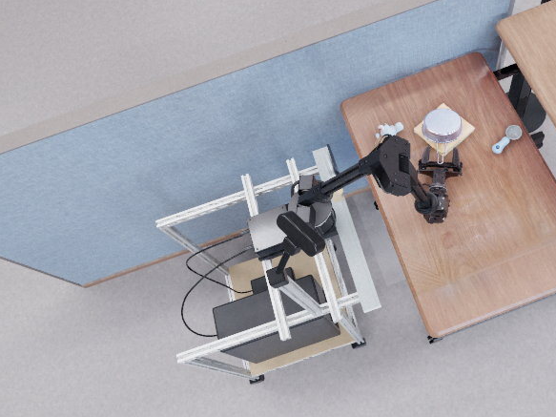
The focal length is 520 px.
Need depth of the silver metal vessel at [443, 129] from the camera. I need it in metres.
1.17 m
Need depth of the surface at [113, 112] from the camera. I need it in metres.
1.22 m
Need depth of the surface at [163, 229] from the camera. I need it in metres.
1.38 m
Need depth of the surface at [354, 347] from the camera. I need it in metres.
1.68 m
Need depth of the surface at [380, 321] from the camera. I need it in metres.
1.73 m
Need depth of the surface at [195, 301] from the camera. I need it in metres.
1.94 m
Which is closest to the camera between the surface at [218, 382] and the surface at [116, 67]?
The surface at [218, 382]
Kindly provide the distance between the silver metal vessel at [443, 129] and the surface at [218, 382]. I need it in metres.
1.15 m
